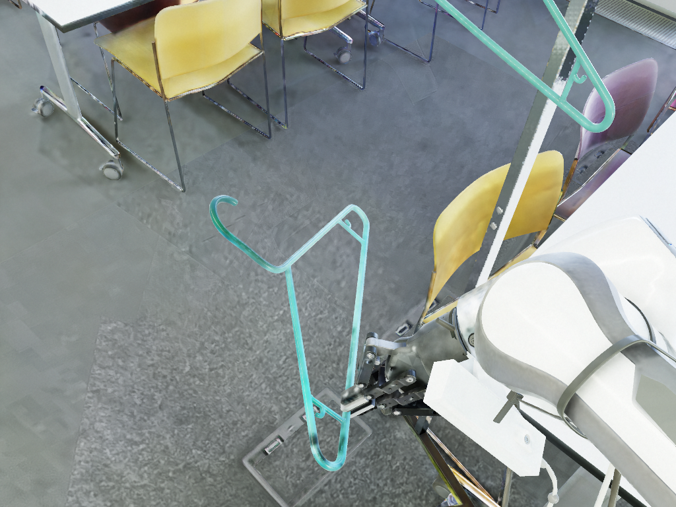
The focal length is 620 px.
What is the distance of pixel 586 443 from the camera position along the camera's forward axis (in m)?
1.10

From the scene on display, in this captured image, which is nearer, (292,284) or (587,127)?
(587,127)

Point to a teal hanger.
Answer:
(333, 467)

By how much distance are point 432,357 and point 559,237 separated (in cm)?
96.1

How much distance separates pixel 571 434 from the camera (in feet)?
3.64

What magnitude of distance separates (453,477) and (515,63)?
124.3cm

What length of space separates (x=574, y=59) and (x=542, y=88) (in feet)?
0.71

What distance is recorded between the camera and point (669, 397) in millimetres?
322

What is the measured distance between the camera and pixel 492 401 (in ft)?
1.70

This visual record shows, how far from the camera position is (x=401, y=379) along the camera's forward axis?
0.60 metres

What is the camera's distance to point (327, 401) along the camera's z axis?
6.306ft

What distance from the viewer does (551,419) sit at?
112.5 centimetres

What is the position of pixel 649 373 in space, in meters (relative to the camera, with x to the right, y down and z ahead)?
(0.167, 0.064, 0.334)

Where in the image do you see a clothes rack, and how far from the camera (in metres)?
(492, 242), 1.109 metres

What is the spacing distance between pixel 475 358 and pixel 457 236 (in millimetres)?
1030

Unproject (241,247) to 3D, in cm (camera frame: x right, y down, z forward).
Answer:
(-10.3, -0.6, 66.9)

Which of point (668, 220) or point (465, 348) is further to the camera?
point (668, 220)

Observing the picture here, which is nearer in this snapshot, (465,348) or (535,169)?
(465,348)

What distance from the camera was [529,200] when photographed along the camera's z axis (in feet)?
5.43
